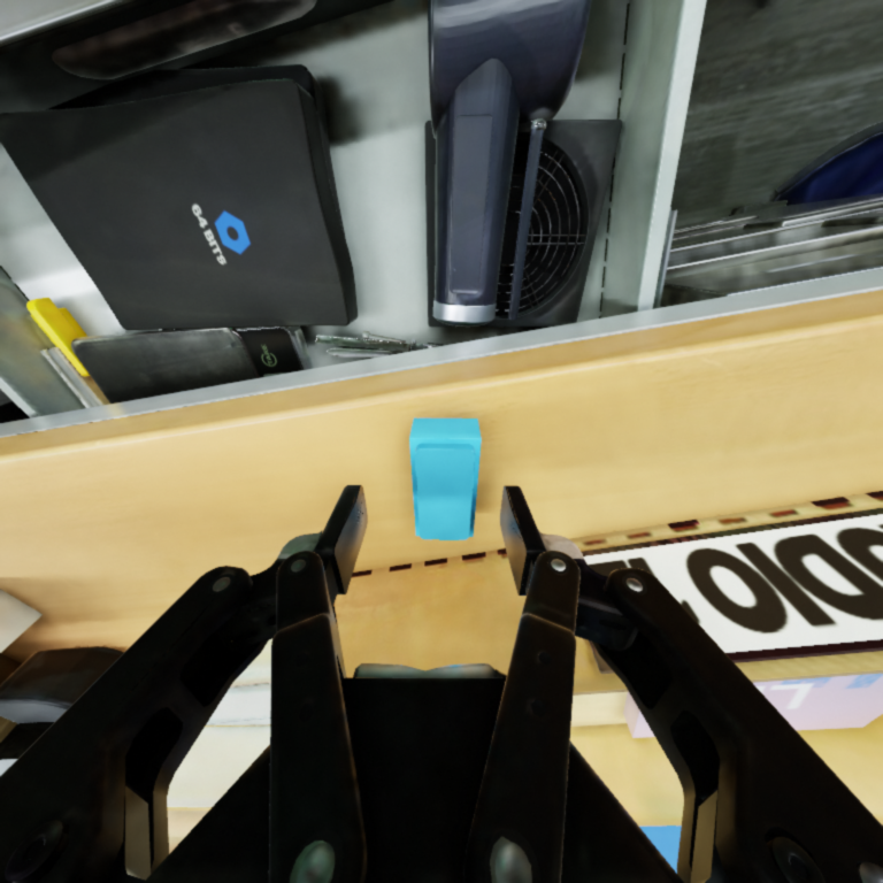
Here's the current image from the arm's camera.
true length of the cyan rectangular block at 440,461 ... 6.5cm
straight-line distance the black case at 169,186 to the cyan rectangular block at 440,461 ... 25.6cm
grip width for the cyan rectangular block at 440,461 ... 3.2cm
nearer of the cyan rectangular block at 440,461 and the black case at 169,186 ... the cyan rectangular block
